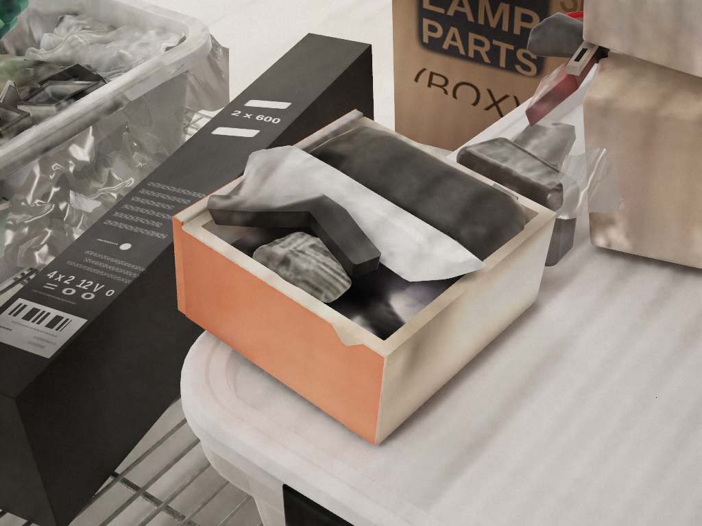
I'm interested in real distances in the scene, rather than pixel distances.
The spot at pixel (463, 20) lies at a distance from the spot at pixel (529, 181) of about 61.9 cm.
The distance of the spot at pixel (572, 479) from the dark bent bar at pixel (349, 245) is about 13.9 cm.
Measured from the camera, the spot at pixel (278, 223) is 47.9 cm away.
